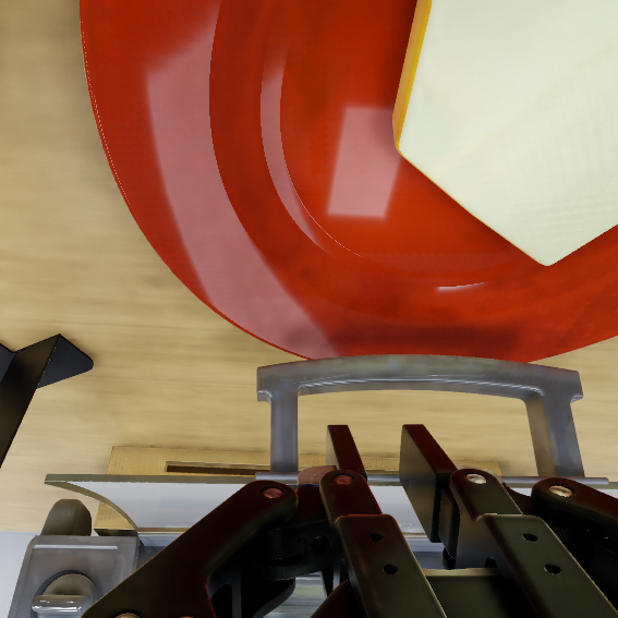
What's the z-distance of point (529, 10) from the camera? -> Roughly 0.131 meters.
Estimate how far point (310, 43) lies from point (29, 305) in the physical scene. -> Roughly 0.183 meters.
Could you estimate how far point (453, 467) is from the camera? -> Roughly 0.134 meters.
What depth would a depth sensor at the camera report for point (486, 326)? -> Roughly 0.239 meters.
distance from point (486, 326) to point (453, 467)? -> Roughly 0.119 meters.
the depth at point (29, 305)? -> Roughly 0.239 meters.
